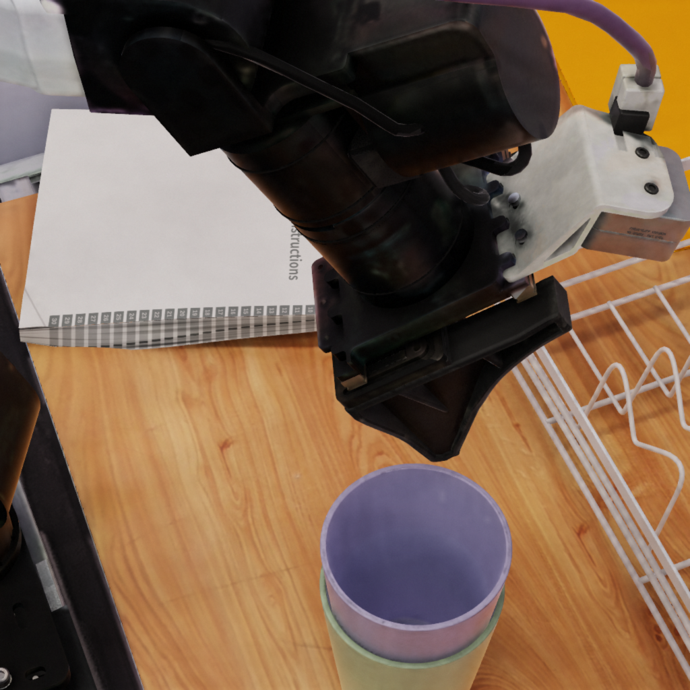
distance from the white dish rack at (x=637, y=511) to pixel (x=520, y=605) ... 5.0 inches
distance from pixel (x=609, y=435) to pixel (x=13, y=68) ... 20.9 inches
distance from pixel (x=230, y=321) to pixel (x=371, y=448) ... 4.5 inches
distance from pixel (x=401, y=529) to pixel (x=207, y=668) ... 6.1 inches
